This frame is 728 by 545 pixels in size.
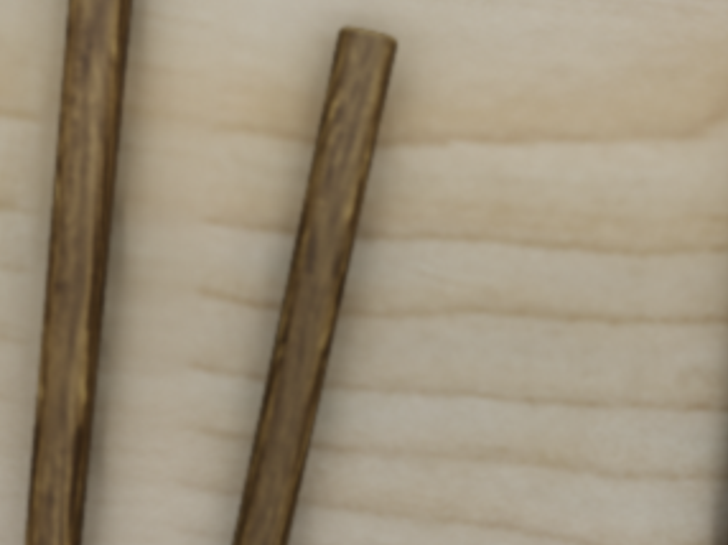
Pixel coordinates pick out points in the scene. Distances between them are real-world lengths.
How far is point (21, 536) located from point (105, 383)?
22 mm

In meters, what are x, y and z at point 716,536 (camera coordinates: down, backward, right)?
(0.034, -0.152, 0.045)

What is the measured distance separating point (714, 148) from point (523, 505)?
0.168ft

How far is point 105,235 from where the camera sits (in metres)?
0.144

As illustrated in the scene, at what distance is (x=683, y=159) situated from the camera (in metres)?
0.150

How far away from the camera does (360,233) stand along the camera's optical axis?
150 millimetres

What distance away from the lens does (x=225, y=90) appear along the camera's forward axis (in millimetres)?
149

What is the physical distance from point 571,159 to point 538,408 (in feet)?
0.105

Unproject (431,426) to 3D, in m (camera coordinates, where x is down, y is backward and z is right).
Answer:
(0.020, -0.151, 0.009)

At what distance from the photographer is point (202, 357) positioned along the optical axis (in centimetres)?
15.0

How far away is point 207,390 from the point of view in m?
0.150

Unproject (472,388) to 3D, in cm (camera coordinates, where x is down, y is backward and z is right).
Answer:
(1.5, -15.1, 1.4)

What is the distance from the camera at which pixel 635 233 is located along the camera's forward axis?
150 millimetres

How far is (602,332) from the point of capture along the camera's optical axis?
0.151 m

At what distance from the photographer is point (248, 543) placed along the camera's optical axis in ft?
0.472
